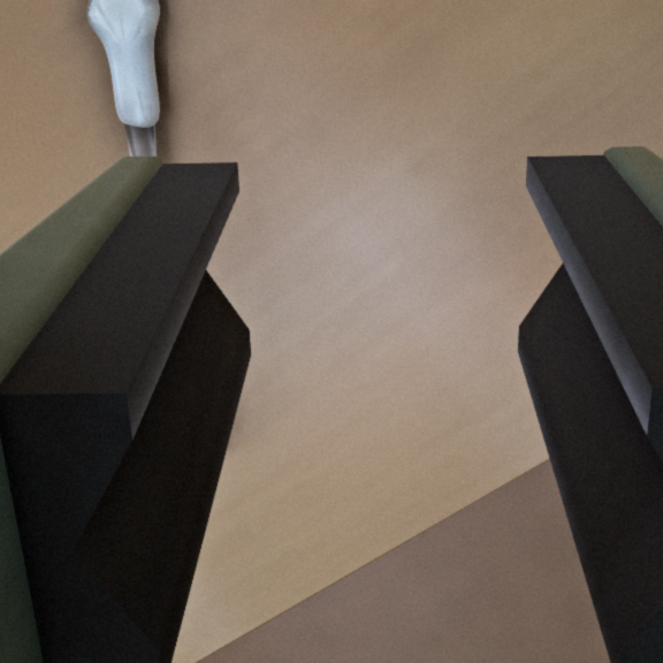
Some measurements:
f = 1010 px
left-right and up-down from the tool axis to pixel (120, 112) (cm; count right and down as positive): [-7, 2]
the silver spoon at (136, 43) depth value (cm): 27
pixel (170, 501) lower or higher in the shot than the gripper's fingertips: lower
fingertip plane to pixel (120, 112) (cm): 18
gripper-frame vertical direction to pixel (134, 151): down
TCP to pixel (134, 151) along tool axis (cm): 18
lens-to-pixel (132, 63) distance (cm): 27
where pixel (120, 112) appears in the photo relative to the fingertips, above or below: above
